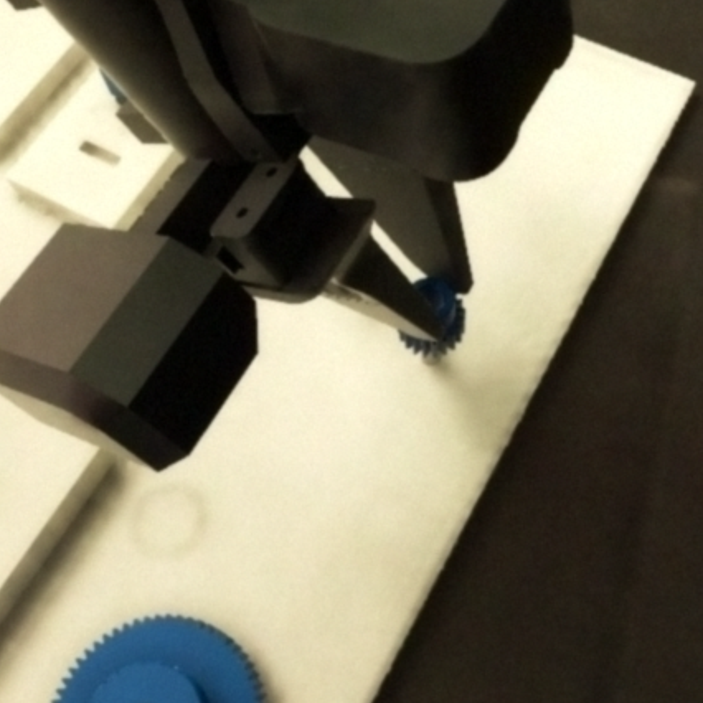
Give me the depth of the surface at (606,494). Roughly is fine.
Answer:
approx. 12 inches
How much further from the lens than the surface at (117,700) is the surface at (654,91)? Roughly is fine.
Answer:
approx. 4 inches
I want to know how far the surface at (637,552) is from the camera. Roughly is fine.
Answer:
approx. 12 inches
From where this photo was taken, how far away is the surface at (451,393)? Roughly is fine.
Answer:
approx. 13 inches
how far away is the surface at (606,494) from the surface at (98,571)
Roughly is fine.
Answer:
approx. 6 inches
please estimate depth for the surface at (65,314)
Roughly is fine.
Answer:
approx. 8 inches
